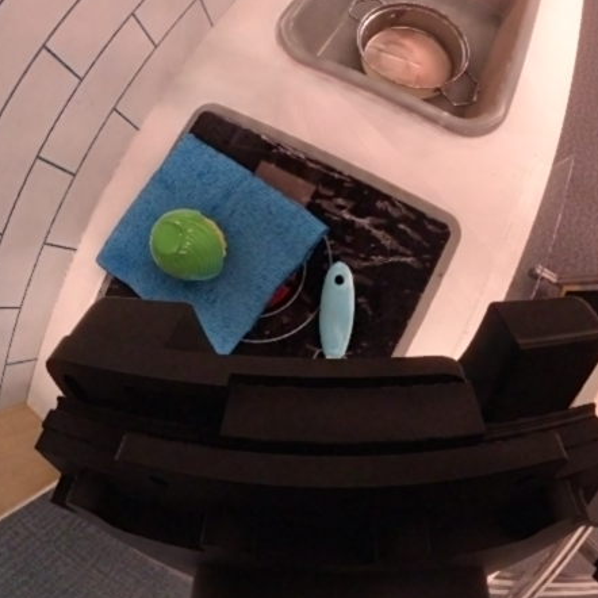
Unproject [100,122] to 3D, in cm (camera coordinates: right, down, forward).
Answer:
(-13.0, -10.5, 18.5)

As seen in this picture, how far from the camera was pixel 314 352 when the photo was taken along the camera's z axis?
0.688 feet

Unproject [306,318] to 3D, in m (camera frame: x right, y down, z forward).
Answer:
(0.004, 0.011, 0.210)

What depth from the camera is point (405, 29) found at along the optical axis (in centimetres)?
25.8

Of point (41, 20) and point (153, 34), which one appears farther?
point (153, 34)

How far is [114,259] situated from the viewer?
0.694 feet

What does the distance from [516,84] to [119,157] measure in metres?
0.294

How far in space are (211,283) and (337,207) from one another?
87mm

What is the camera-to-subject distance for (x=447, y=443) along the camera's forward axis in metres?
0.035

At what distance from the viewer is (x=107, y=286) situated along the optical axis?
0.223 metres

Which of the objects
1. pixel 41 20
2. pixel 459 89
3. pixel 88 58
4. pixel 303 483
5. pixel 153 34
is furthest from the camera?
pixel 459 89

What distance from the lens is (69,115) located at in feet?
0.521

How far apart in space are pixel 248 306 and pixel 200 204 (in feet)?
0.222

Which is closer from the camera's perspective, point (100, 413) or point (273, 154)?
point (100, 413)

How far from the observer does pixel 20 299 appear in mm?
196

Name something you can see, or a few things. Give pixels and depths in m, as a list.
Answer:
- silver metal pot [380,35]: 0.262 m

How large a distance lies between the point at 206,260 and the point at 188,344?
0.125 m

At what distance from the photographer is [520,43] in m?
0.184
